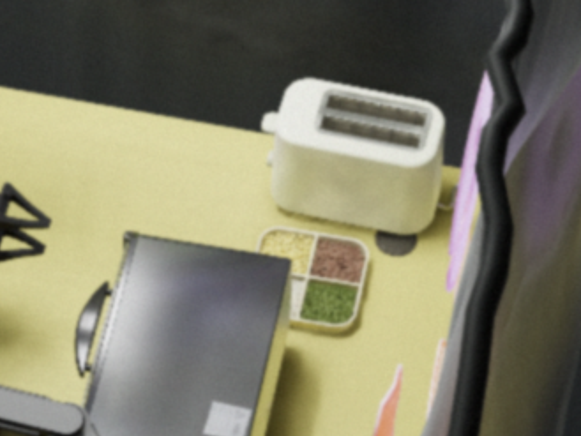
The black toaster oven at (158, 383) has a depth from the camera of 12.7 ft.
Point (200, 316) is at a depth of 12.9 ft.
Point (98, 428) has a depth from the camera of 12.6 ft.
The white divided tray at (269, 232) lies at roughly 14.0 ft from the camera.
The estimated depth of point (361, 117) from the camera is 13.8 ft.
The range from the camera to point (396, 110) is 13.9 ft.
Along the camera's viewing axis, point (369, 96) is 13.9 ft out.
